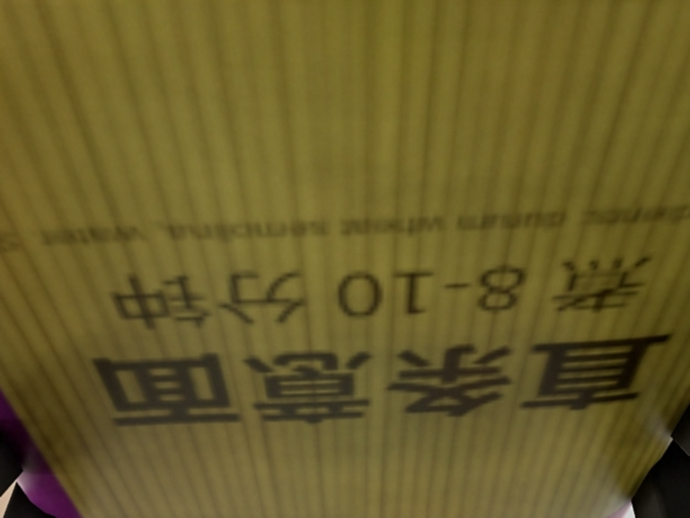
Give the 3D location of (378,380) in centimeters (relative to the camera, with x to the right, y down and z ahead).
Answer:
(0.3, 1.2, 8.2)

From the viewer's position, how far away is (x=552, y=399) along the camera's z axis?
3.38 inches

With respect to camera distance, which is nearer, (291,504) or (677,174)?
(677,174)

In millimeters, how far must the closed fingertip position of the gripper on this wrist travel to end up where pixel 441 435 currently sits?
31

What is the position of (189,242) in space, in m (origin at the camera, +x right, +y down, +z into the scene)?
(-0.013, -0.001, 0.066)

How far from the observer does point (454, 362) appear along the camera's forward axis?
0.263 ft

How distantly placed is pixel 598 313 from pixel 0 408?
0.200ft

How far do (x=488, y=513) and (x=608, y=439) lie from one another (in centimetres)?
2.1

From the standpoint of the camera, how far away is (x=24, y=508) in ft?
0.343

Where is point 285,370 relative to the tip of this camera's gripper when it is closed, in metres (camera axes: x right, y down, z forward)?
(-0.007, -0.003, -0.039)

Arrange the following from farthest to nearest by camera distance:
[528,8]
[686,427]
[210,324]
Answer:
[686,427] > [210,324] > [528,8]

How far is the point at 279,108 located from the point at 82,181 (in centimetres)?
1.7

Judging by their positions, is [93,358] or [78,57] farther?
[93,358]

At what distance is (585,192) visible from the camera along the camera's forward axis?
64 mm

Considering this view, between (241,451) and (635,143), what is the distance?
0.182ft

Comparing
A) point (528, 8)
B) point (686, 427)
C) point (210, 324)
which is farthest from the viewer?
point (686, 427)

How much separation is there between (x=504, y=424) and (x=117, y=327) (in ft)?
0.142

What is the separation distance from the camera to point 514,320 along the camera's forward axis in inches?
2.97

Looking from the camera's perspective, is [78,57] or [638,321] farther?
[638,321]

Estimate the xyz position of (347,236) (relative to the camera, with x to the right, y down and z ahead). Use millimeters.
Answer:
(0, -2, 66)

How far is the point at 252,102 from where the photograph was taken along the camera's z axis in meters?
0.056

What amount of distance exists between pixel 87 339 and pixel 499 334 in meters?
0.039

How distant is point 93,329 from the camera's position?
0.074m

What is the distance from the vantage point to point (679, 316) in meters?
0.077

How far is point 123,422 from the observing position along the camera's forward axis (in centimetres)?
8.6

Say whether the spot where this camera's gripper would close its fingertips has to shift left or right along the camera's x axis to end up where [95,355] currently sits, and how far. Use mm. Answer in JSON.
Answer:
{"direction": "left", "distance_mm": 25}
